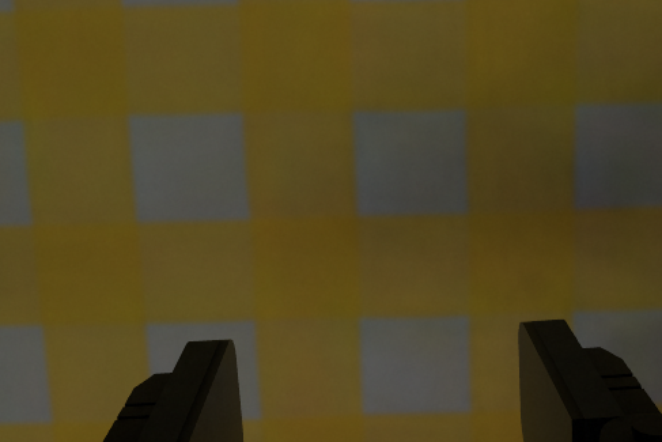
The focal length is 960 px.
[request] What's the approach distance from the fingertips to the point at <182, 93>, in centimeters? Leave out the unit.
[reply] 9.8
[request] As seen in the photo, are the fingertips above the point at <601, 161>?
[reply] no
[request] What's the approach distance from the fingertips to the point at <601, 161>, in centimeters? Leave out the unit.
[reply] 9.7
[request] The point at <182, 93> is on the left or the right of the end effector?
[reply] left
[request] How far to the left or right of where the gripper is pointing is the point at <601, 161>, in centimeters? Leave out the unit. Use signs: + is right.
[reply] 5.8
